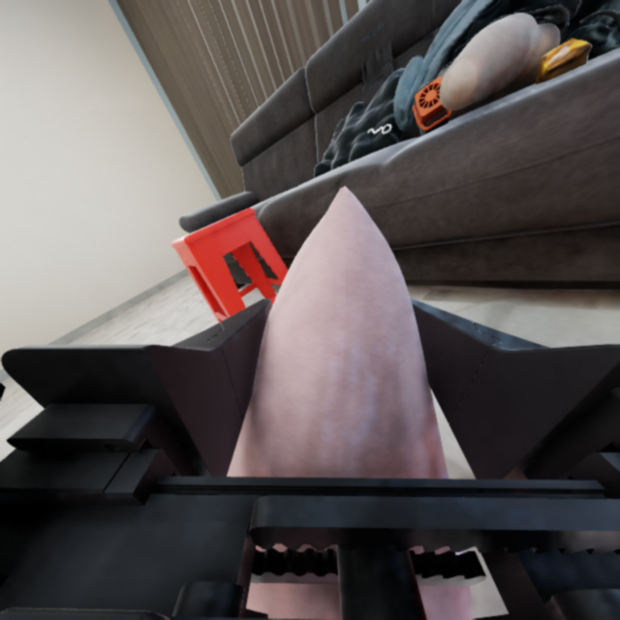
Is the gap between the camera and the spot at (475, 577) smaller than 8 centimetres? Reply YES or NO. YES
